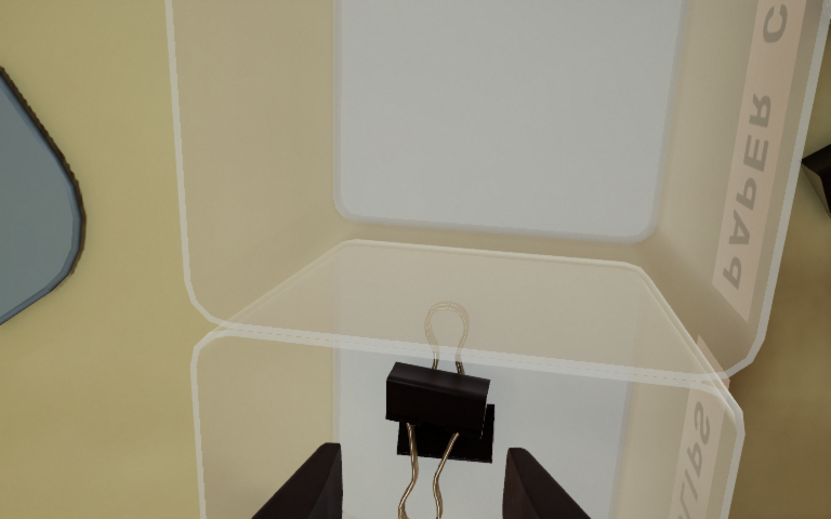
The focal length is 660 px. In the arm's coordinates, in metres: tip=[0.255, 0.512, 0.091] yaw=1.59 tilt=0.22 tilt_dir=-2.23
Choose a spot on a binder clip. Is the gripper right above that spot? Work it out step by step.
Binder clip: at (445, 406)
Where the gripper would land: (440, 414)
Gap right in the picture ≈ 0.001 m
Gap up in the picture ≈ 0.002 m
Picture right, in the arm's axes = (cos(yaw), sin(yaw)) = (cos(1.59), sin(1.59)) = (-0.019, 1.000)
Picture up, in the arm's axes = (-sin(yaw), cos(yaw)) = (-1.000, -0.019)
Move = gap right × picture right + gap up × picture up = 0.001 × (-0.019, 1.000) + 0.002 × (-1.000, -0.019) = (-0.002, 0.001) m
New position = tip + move = (0.255, 0.512) + (-0.002, 0.001) = (0.253, 0.513) m
Distance to move = √((-0.002)² + 0.001²) = 0.002 m
Lined up (within 0.02 m)? 0.002 < 0.02, so yes
